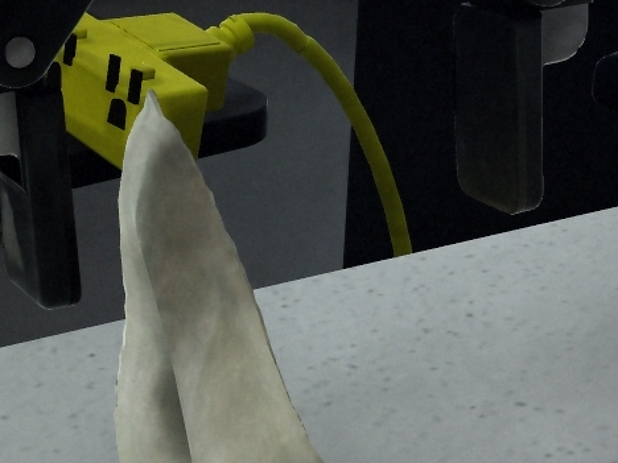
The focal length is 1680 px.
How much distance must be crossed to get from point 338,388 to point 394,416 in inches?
0.70

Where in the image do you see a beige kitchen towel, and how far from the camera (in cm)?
(182,288), 29.0 cm

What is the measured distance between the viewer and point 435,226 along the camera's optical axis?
7.428ft

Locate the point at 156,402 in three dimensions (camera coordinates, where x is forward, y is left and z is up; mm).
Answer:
(309, 28, -32)

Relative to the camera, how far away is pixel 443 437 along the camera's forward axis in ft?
1.311

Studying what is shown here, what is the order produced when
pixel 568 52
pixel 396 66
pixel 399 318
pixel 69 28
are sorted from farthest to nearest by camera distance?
pixel 396 66 > pixel 399 318 > pixel 568 52 > pixel 69 28

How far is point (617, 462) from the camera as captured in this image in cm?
39.3

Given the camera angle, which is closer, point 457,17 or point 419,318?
point 457,17

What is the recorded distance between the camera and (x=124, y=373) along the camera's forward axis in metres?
0.314

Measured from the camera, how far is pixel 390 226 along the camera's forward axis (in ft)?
2.366

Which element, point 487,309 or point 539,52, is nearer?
point 539,52

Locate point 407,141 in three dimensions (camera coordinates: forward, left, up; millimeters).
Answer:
(2196, -128, 117)

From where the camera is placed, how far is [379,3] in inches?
82.62

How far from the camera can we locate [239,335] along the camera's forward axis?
0.924 ft

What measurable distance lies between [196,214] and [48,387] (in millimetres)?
133

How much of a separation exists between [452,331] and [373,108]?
5.667ft

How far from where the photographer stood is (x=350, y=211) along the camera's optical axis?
222.2cm
